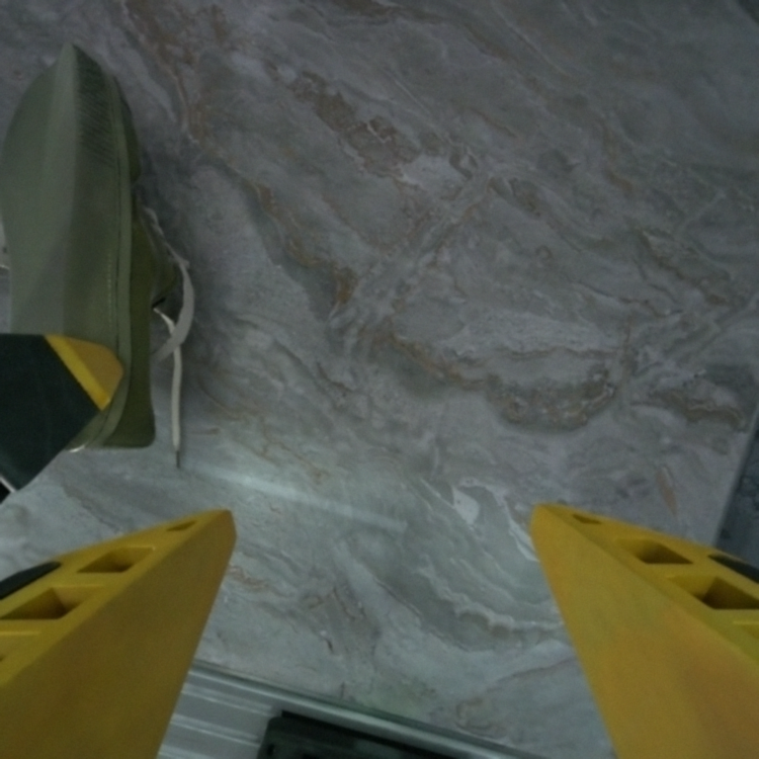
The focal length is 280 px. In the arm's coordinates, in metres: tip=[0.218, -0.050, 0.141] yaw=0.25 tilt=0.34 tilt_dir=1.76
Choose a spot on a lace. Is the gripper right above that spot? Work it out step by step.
Lace: at (186, 320)
Going straight down, the gripper lands at: (376, 424)
Offset right in the picture ≈ -0.131 m
Offset up in the picture ≈ 0.082 m
Picture right, in the arm's axes = (cos(yaw), sin(yaw)) = (cos(0.25), sin(0.25)) = (0.969, 0.247)
Picture up, in the arm's axes = (-sin(yaw), cos(yaw)) = (-0.247, 0.969)
Move = offset right × picture right + offset up × picture up = -0.131 × (0.969, 0.247) + 0.082 × (-0.247, 0.969) = (-0.147, 0.047) m
Target = tip + move = (0.218, -0.050) + (-0.147, 0.047) = (0.071, -0.003) m
Length of the move = √((-0.147)² + 0.047²) = 0.154 m
Lined up (within 0.02 m)? 0.154 ≥ 0.02, so no
